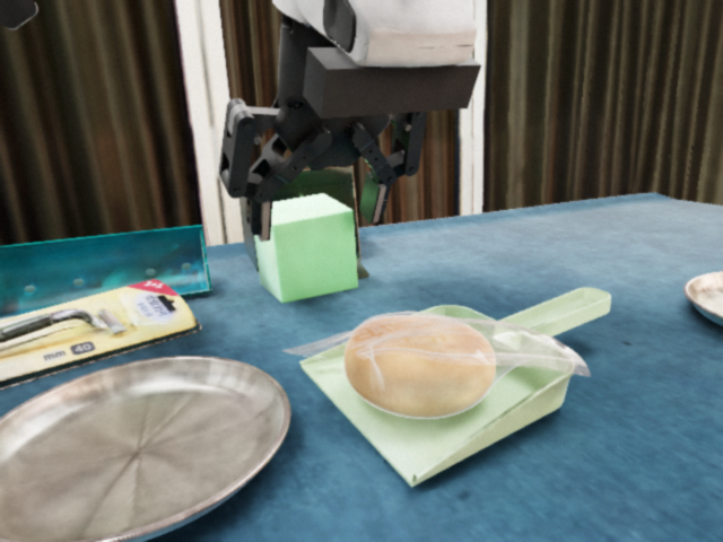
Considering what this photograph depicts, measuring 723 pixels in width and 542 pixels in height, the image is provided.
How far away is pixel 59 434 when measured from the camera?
0.257 m

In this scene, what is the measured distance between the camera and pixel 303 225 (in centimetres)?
42.0

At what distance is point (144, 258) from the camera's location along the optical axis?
1.501 feet

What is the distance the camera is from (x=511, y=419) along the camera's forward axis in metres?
0.237

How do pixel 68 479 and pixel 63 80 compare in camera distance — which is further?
pixel 63 80

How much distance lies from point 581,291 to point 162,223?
0.510m

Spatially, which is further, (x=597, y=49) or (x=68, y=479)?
(x=597, y=49)

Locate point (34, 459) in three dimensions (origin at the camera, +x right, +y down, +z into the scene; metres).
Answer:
(-0.148, 0.085, 0.239)

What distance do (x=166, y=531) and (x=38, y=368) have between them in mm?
187

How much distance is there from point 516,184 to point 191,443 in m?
0.831

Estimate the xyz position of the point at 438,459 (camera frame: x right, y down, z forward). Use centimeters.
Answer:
(3.2, 7.7, 21.5)

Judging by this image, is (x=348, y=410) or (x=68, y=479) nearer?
(x=68, y=479)

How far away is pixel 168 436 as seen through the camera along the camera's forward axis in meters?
0.252

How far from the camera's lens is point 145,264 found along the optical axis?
1.506 feet

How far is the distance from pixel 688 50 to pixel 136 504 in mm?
930

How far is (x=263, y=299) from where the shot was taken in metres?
0.442

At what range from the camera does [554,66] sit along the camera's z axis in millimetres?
876
